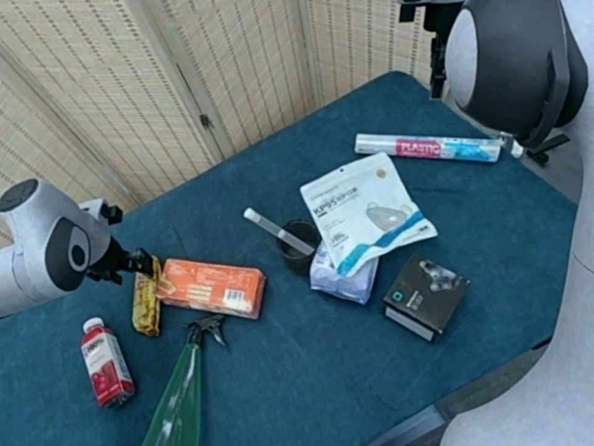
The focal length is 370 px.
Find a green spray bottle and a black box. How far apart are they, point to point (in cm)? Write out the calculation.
Green spray bottle: at (170, 419), depth ≈ 63.6 cm
Black box: at (425, 309), depth ≈ 61.9 cm
Gap across the image ≈ 46.7 cm
Depth gap = 63.6 − 61.9 = 1.7 cm
Total distance = √(gap across the image² + depth gap²) = √(46.7² + 1.7²) = 46.7 cm
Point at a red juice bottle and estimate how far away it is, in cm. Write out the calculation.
Location: (112, 381)
Opposite edges: (93, 324), (119, 405)
Span in the image = √((119 − 93)² + (405 − 324)²) = 85 px
Actual span ≈ 17.4 cm
Depth = focal length × actual span ÷ span in the image = 370 × 17.4 ÷ 85 = 75.7 cm
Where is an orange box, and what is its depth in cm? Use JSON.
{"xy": [240, 299], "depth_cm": 74.4}
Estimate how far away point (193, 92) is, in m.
0.890
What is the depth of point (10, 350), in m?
0.890
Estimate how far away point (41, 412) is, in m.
0.788
